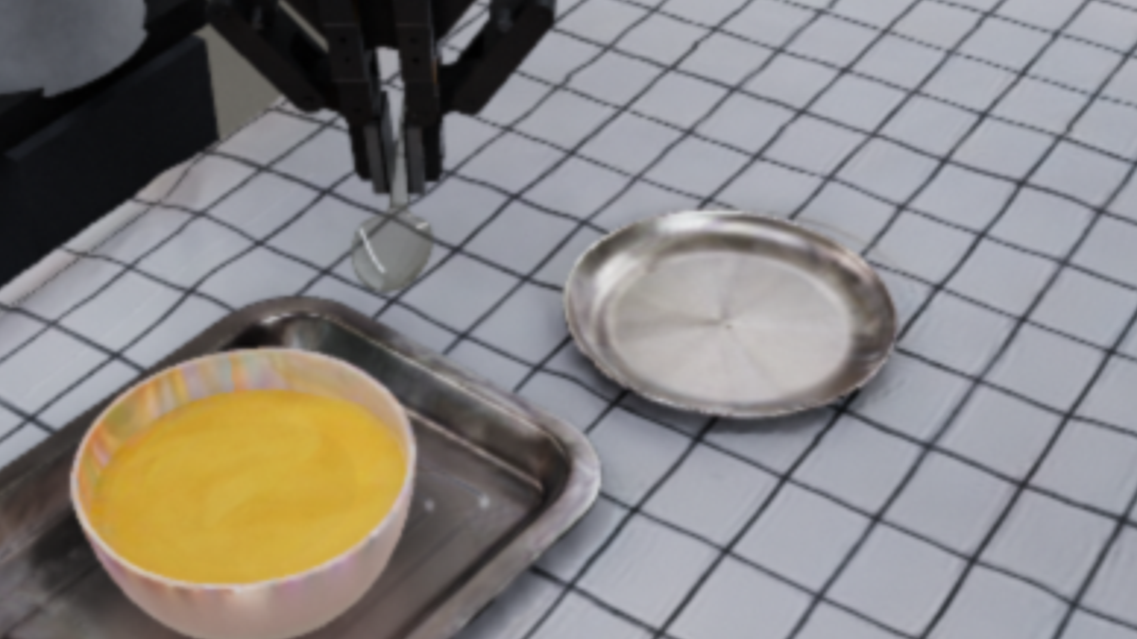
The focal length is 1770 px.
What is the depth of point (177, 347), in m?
0.741
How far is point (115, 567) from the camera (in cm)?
57.3
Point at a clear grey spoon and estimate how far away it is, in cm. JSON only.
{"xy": [391, 241], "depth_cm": 68.0}
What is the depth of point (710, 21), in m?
0.952
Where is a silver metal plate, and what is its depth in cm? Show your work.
Location: (716, 300)
Endpoints: (562, 294), (896, 331)
Apparent span = √((896 − 562)² + (331 − 294)²) = 336 px
Actual span ≈ 13.9 cm
Distance from the camera = focal length × actual span / apparent span = 1770 × 13.9 / 336 = 73.2 cm
